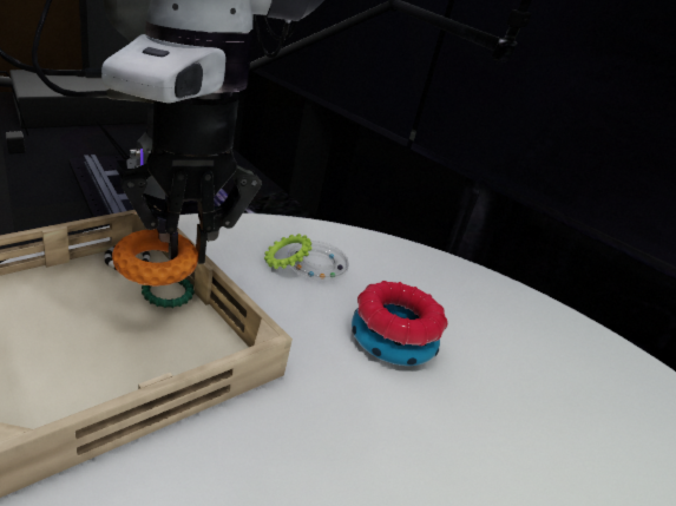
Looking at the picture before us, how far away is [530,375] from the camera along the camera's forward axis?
625 millimetres

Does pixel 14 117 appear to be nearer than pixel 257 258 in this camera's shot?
No

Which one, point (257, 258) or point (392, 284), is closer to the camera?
point (392, 284)

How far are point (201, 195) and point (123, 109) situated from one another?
3.632 feet

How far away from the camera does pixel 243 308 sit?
1.776ft

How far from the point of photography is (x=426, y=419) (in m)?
0.525

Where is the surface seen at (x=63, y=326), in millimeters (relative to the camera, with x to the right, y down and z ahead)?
(-301, 80, 486)

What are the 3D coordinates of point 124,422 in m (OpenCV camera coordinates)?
(-0.179, 0.140, 0.382)

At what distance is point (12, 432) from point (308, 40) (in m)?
1.237

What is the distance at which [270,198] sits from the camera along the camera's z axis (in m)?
1.125

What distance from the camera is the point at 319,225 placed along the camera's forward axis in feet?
2.693

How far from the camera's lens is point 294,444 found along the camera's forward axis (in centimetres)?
45.3

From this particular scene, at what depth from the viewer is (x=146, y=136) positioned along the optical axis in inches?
34.74

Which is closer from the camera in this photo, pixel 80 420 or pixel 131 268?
pixel 80 420

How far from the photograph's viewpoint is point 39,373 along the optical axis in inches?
16.81

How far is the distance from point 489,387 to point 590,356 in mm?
163

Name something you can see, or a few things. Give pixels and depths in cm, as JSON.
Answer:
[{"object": "red ring", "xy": [428, 320], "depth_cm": 57.1}, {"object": "blue ring", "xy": [373, 339], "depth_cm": 57.0}, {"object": "wooden tray", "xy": [30, 352], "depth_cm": 44.4}, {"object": "orange ring", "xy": [181, 271], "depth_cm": 46.9}]

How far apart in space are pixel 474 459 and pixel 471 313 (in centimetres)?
23.6
